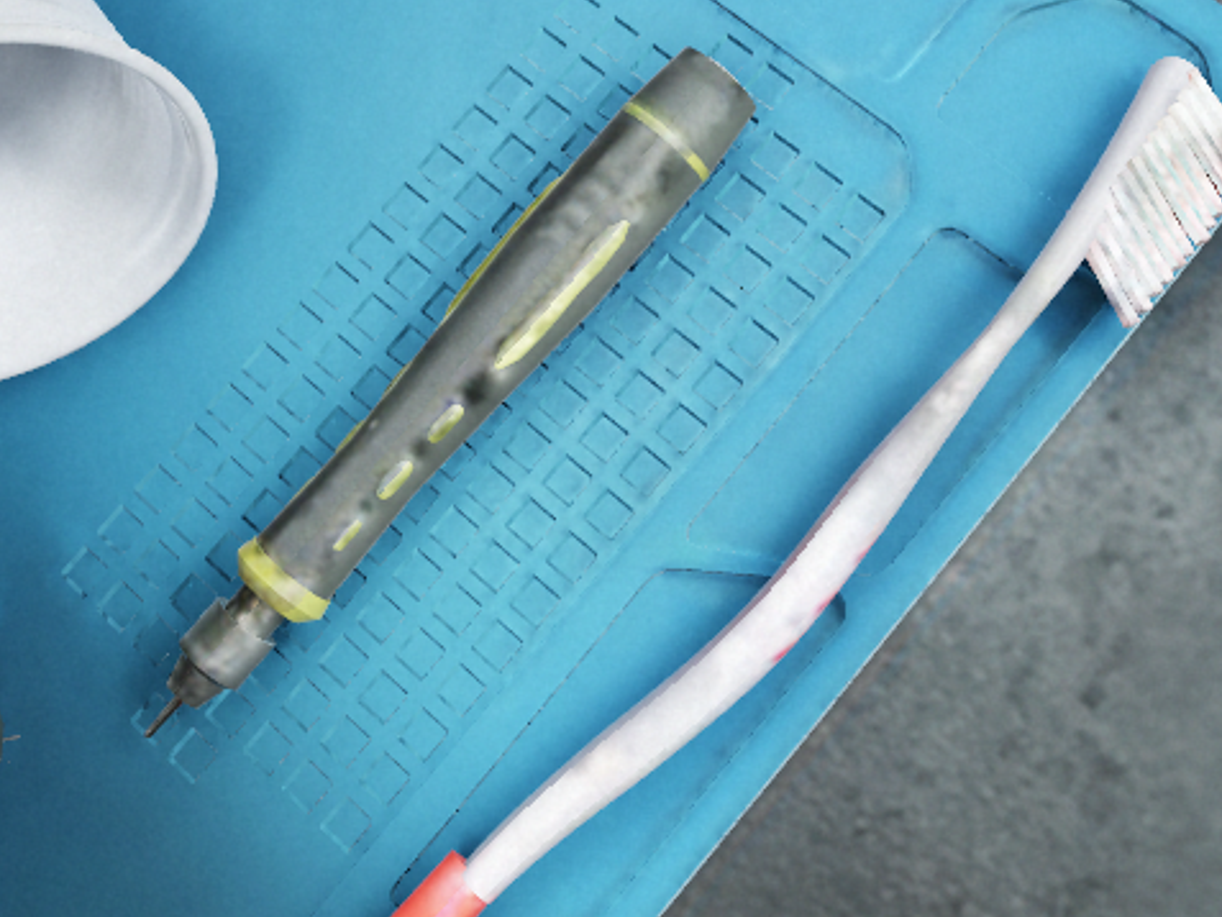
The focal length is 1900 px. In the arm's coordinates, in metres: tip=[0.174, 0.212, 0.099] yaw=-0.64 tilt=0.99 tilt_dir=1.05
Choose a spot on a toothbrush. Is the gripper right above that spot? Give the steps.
Toothbrush: pixel (1156, 188)
Where the gripper would land: (938, 801)
Gap right in the image ≈ 0.033 m
Gap up in the image ≈ 0.079 m
Image right, in the arm's axes = (cos(yaw), sin(yaw)) = (cos(-0.64), sin(-0.64)) = (0.802, -0.597)
Image up, in the arm's axes = (-sin(yaw), cos(yaw)) = (0.597, 0.802)
Move = gap right * image right + gap up * image up = 0.033 * (0.802, -0.597) + 0.079 * (0.597, 0.802) = (0.074, 0.044) m
Goal = tip + move = (0.174, 0.212) + (0.074, 0.044) = (0.248, 0.256) m
Distance to move = sqrt(0.074^2 + 0.044^2) = 0.086 m
Lined up (within 0.02 m)? 0.086 >= 0.02, so no
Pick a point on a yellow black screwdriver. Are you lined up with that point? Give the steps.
Yellow black screwdriver: pixel (577, 254)
Where the gripper would land: (938, 801)
Gap right in the image ≈ -0.046 m
Gap up in the image ≈ 0.073 m
Image right, in the arm's axes = (cos(yaw), sin(yaw)) = (cos(-0.64), sin(-0.64)) = (0.802, -0.597)
Image up, in the arm's axes = (-sin(yaw), cos(yaw)) = (0.597, 0.802)
Move = gap right * image right + gap up * image up = -0.046 * (0.802, -0.597) + 0.073 * (0.597, 0.802) = (0.007, 0.086) m
Goal = tip + move = (0.174, 0.212) + (0.007, 0.086) = (0.181, 0.298) m
Distance to move = sqrt(0.007^2 + 0.086^2) = 0.086 m
Lined up (within 0.02 m)? 0.086 >= 0.02, so no
